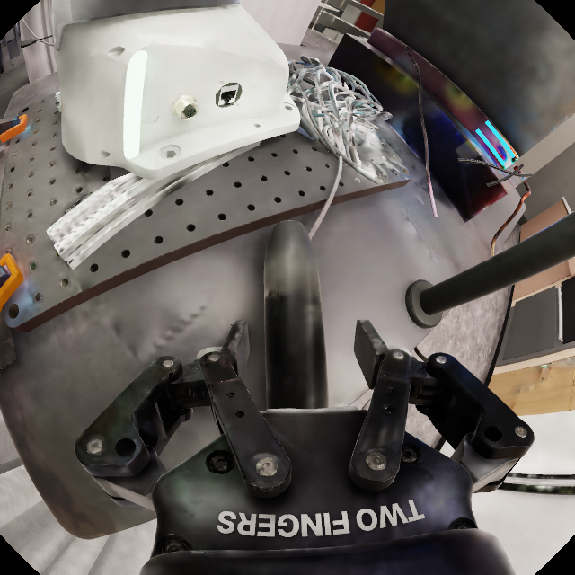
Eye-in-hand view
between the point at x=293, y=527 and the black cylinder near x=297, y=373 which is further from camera The black cylinder near x=297, y=373.
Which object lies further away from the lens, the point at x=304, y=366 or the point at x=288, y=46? The point at x=288, y=46.
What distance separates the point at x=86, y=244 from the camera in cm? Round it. 14 centimeters.
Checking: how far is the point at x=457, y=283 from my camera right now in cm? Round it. 19 centimeters.
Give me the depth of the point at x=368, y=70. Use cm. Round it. 33 centimeters.
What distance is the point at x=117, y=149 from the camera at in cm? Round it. 13 centimeters.
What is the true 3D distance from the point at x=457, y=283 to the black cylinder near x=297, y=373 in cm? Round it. 15 centimeters.
